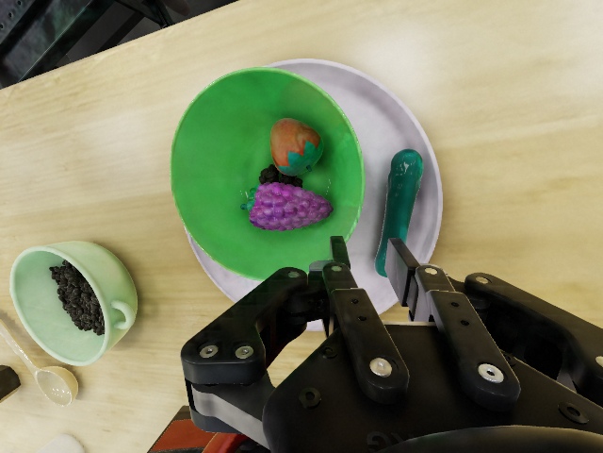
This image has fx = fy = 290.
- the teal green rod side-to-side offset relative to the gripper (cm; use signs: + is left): -4
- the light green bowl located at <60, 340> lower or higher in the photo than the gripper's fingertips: lower
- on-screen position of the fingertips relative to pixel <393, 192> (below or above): below
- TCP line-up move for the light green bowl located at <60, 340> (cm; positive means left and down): (+36, +21)
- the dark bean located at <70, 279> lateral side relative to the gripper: left
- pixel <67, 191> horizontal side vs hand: left
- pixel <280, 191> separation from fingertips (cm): 10
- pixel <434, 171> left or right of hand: right
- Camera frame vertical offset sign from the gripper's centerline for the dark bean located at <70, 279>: down
